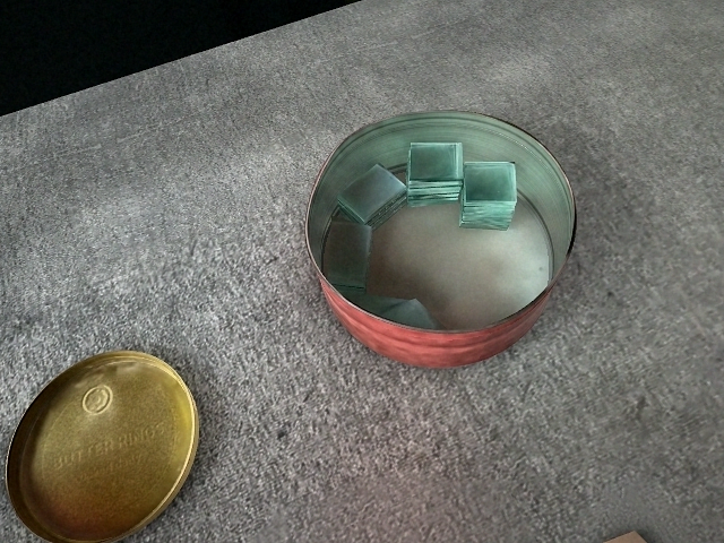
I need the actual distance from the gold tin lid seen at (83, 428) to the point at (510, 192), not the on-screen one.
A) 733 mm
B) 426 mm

B

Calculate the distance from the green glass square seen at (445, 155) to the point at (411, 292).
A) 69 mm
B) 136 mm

B

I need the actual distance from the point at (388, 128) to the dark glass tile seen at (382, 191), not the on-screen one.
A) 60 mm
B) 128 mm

A

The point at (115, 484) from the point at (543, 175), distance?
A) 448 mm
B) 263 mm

A

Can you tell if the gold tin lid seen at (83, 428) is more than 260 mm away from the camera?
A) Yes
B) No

A

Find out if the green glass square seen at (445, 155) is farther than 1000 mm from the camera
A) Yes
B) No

B

